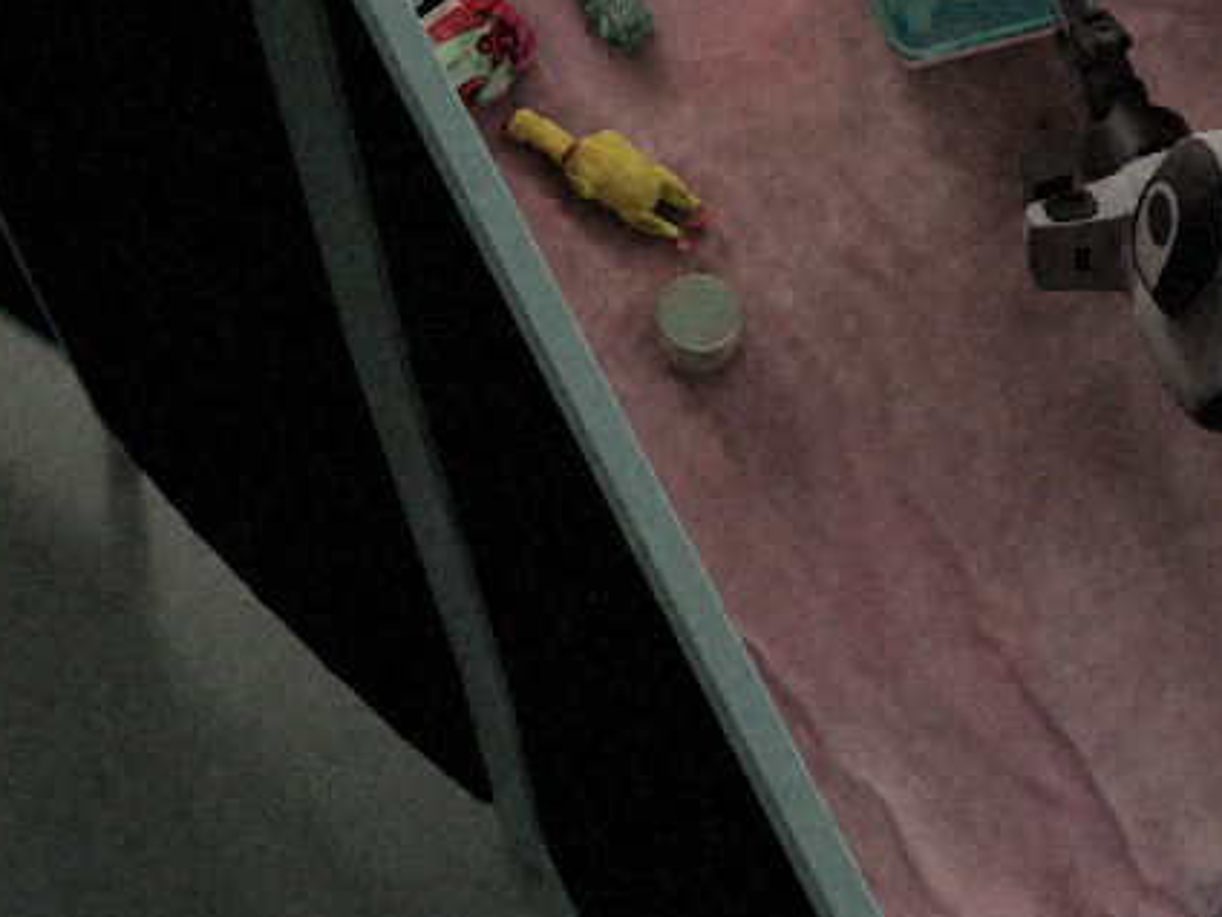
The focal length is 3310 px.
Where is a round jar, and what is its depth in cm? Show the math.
Pixel: (696, 307)
Opposite edges: (698, 273), (698, 365)
Apparent size = 365 - 273 = 92 px
Physical size ≈ 5.9 cm
Depth = focal length * physical size / apparent size = 3310 * 5.9 / 92 = 212.3 cm
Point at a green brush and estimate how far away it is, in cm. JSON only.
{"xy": [623, 7], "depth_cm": 221.5}
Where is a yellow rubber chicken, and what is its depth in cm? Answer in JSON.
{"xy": [606, 165], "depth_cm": 215.7}
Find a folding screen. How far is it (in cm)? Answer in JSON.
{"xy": [220, 79], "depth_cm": 141.7}
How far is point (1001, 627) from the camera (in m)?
2.062
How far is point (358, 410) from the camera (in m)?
1.762
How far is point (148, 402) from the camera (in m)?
2.368
